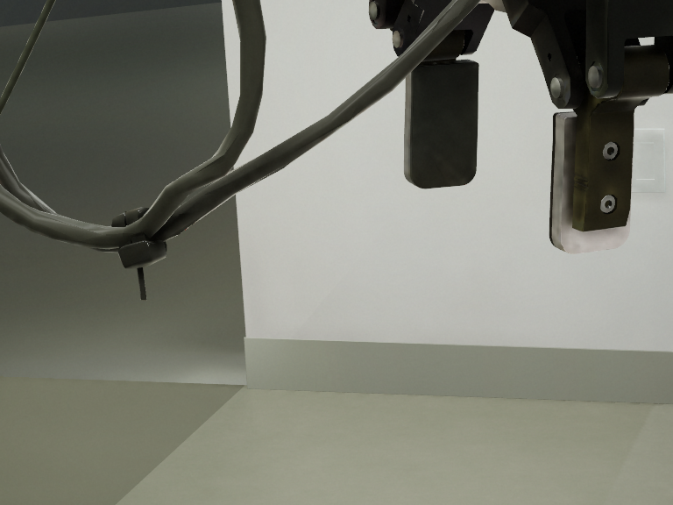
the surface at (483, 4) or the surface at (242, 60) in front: surface at (242, 60)
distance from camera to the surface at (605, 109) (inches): 23.6
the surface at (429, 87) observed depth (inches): 27.2
